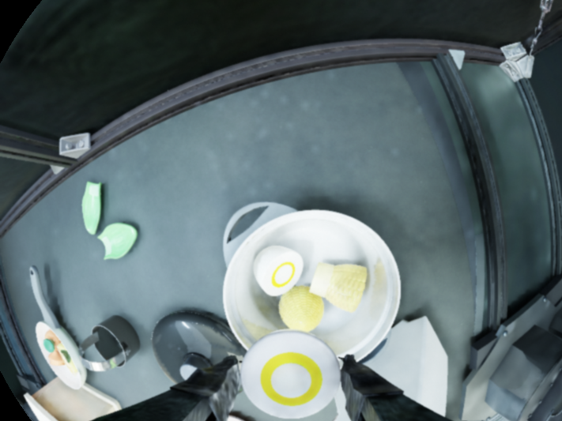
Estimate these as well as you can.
Q1. Which is closer to the end-of-arm tool, the white egg at column 268, row 271 or the grey metal cylinder at column 126, row 332?
A1. white egg

Q2. How far left or right should I steer the arm to line up with the frying pan at column 67, row 338? Measure in mm. Digits only. Use signs: + is right.
A2. -324

Q3. Work out whether, in its camera frame, the gripper shifts up or down to point straight at the frying pan at column 67, row 338.
A3. down

Q4. Tell me how much farther the gripper must advance to line up with the frying pan at column 67, row 338. Measure in mm. Digits only.
A4. 65

